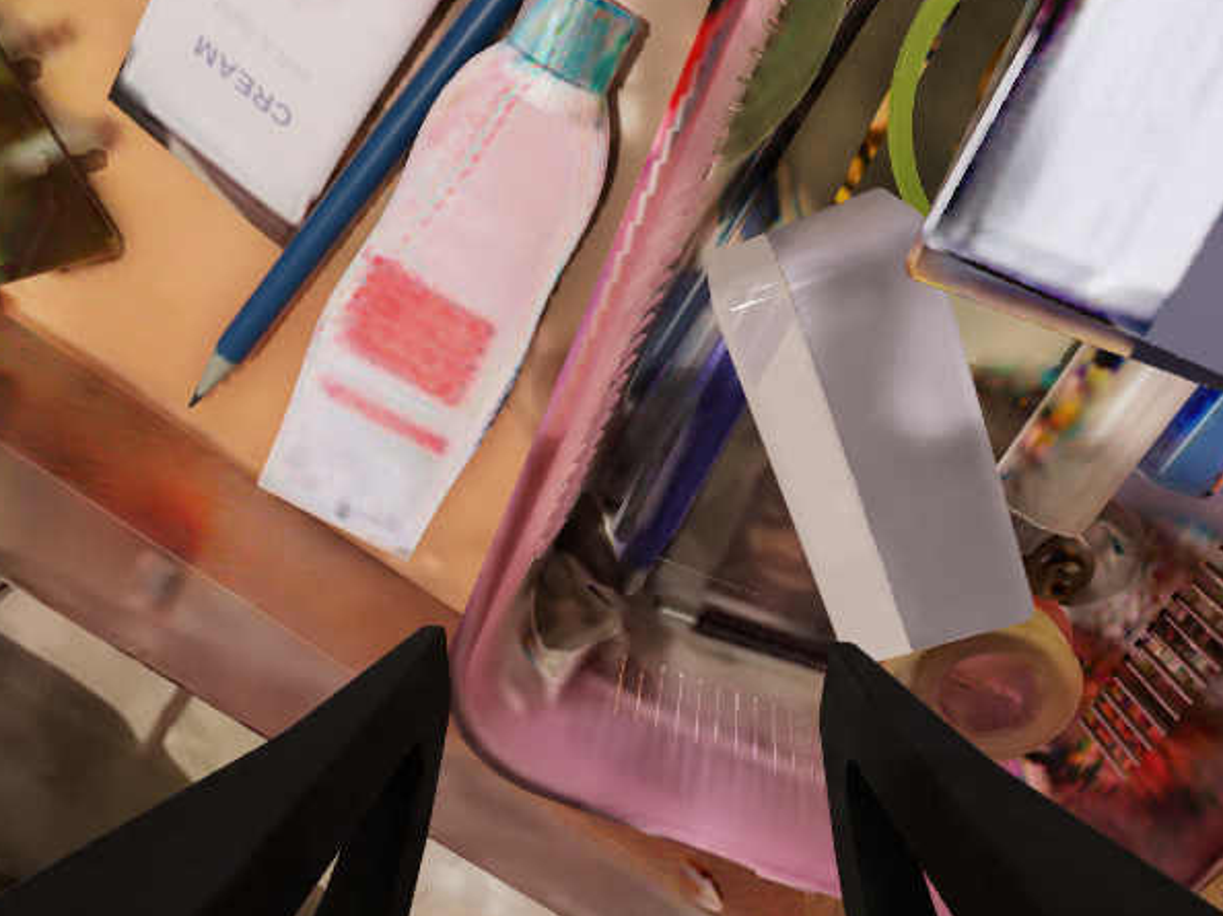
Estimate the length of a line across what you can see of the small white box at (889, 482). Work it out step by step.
Real span ≈ 8.5 cm
Opposite edges: (803, 218), (942, 644)
Apparent span = √((942 - 803)² + (644 - 218)²) = 448 px
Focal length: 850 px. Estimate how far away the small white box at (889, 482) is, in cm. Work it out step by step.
Distance = focal length × real span / apparent span = 850 × 8.5 / 448 = 16.1 cm
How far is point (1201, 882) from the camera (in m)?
0.161
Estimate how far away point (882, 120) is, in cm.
15.7
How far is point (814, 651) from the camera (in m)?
0.205
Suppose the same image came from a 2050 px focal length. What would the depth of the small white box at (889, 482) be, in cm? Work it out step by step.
Distance = focal length × real span / apparent span = 2050 × 8.5 / 448 = 38.9 cm
